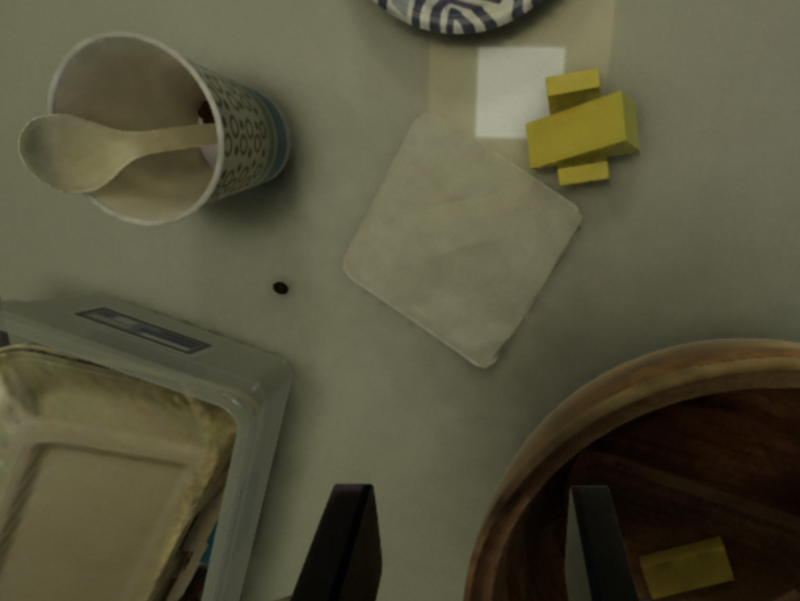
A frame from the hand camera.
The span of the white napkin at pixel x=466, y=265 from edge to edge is 0.127 meters.
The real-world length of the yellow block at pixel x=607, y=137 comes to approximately 0.065 meters.
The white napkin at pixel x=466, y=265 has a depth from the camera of 0.417 meters.
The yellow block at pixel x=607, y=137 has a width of 0.031 meters.
